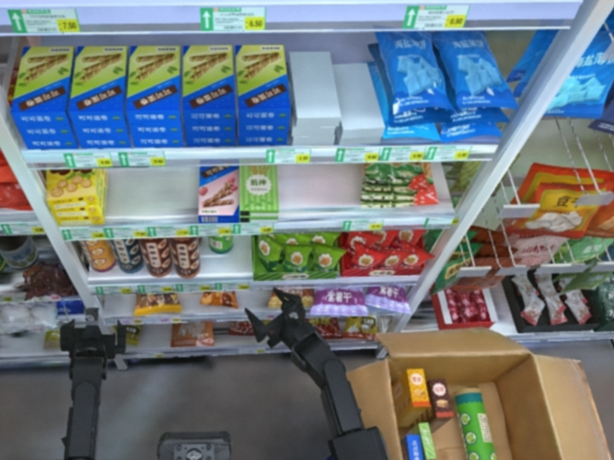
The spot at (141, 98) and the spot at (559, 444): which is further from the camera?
I think the spot at (559, 444).
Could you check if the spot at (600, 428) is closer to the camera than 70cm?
Nope
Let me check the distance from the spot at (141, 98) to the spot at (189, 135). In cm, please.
The distance is about 10.0cm.
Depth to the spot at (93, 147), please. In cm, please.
98.5cm or so.
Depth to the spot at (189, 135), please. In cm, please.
About 98.8cm.
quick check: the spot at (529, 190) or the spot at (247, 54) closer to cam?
The spot at (247, 54) is the nearer one.
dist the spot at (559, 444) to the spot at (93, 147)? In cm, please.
Roughly 115.6cm.
